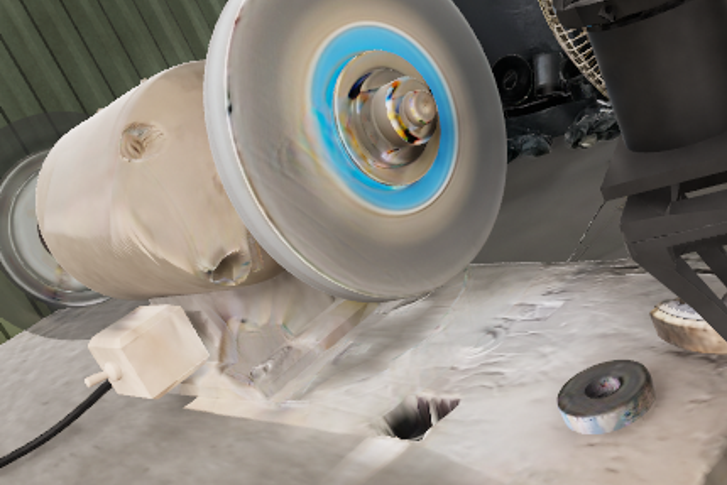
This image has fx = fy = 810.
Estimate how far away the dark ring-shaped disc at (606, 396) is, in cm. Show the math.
Actual size ≈ 4.5 cm
Endpoints: (561, 412), (652, 381)
Size in pixels = √((652 - 561)² + (412 - 381)²) = 96 px
Distance = focal length × actual size / size in pixels = 810 × 4.5 / 96 = 38.0 cm
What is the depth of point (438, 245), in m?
0.476
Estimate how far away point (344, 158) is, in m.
0.435
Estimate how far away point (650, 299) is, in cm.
48.1
